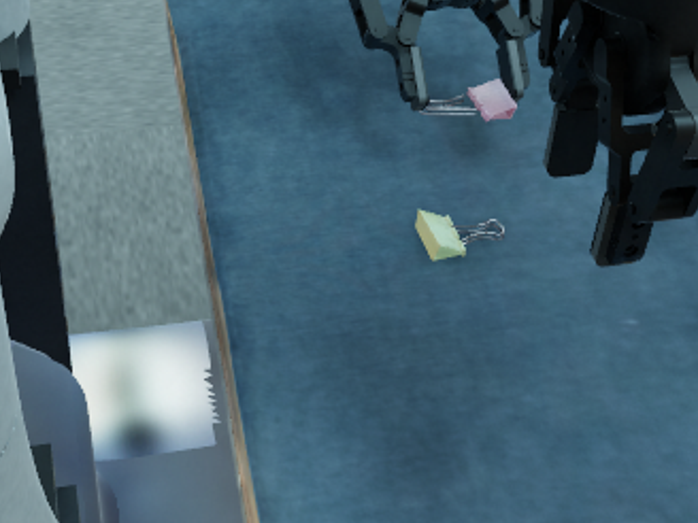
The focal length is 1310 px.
* **more remote of the spot at x=288, y=66 and the spot at x=286, y=349:** The spot at x=288, y=66
* **camera-to-yellow binder clip at x=433, y=234 distance:** 0.81 m
* **the spot at x=252, y=332 or the spot at x=15, y=222 nearer camera:** The spot at x=252, y=332
* **the spot at x=15, y=222–the yellow binder clip at x=433, y=234 distance:** 0.37 m
* **Distance (the spot at x=28, y=124, the spot at x=447, y=309):** 0.36 m
